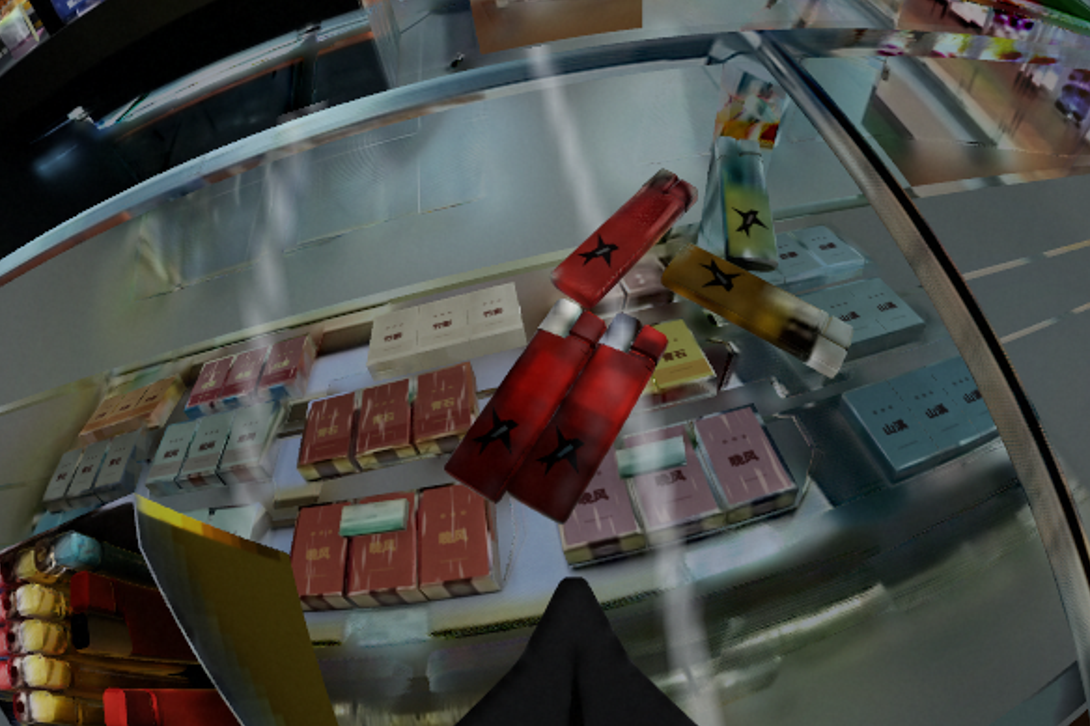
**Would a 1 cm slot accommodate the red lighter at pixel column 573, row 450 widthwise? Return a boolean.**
False

